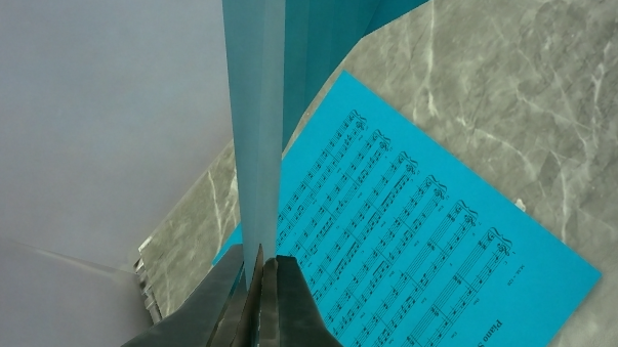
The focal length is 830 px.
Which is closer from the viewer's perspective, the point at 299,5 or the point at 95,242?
the point at 299,5

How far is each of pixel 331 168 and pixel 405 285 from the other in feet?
0.430

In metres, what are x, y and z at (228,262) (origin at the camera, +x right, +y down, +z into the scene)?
(-0.013, 0.014, 0.132)

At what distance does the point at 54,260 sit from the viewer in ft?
2.646

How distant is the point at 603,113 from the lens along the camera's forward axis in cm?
53.1

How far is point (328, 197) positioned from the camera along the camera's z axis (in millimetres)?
673

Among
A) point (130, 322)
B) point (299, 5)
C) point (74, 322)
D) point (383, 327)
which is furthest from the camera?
point (130, 322)

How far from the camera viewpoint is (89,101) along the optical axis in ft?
2.364

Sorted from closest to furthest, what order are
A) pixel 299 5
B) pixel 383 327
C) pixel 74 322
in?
pixel 299 5, pixel 383 327, pixel 74 322

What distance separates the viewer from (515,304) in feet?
1.739

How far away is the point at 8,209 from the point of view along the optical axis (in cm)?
76.0

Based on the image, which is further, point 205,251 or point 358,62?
point 205,251

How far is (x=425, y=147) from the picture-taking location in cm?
62.0

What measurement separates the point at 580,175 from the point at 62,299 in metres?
0.483

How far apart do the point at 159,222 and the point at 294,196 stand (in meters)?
0.203

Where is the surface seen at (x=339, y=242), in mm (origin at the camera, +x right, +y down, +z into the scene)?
(24, 54, 649)

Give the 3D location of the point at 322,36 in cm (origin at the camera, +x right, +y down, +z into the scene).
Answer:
(0.5, -4.6, 28.0)

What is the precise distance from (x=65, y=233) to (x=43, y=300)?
0.077 m

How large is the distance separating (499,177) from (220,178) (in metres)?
0.300

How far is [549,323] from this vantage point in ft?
1.673

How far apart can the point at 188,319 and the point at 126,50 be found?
24.68 inches

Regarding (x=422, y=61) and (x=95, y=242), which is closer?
(x=422, y=61)

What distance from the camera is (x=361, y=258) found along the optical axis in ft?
2.064
